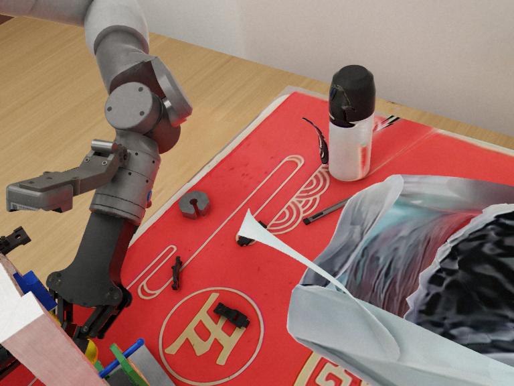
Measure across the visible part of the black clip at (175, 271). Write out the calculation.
Actual size ≈ 5.4 cm
Edge pixels: (173, 290), (178, 256)
Apparent size = √((178 - 173)² + (290 - 256)²) = 34 px
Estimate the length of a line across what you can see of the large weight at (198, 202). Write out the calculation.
Actual size ≈ 4.9 cm
Edge pixels: (180, 210), (208, 199)
Apparent size = √((208 - 180)² + (210 - 199)²) = 30 px
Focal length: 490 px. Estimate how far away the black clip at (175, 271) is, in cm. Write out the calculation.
Depth = focal length × actual size / apparent size = 490 × 5.4 / 34 = 77.8 cm
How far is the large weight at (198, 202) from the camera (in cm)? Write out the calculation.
Depth = focal length × actual size / apparent size = 490 × 4.9 / 30 = 80.0 cm
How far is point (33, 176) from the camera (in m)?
2.18
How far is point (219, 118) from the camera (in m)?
2.31
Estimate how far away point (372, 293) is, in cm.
57.7
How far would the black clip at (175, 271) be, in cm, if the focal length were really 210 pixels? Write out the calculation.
Depth = focal length × actual size / apparent size = 210 × 5.4 / 34 = 33.4 cm
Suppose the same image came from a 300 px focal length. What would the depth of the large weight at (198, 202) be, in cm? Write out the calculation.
Depth = focal length × actual size / apparent size = 300 × 4.9 / 30 = 49.0 cm
